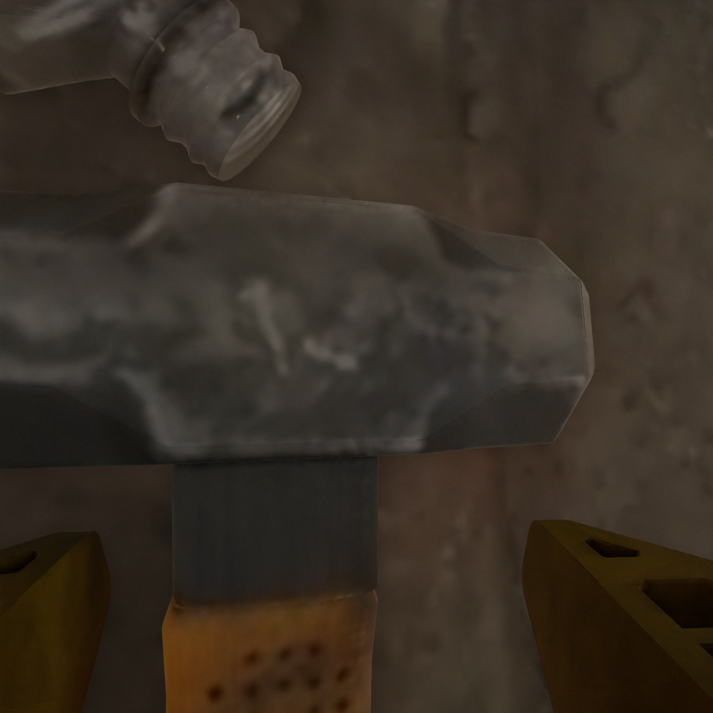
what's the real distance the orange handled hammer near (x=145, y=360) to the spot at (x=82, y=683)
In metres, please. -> 0.047 metres
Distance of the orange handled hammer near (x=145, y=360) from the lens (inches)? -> 3.1 inches
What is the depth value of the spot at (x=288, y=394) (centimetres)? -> 8.4 centimetres
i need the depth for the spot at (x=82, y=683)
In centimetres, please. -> 8.7 centimetres
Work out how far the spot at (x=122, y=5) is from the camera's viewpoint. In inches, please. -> 4.0 inches
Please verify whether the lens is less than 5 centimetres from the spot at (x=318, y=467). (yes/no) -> no
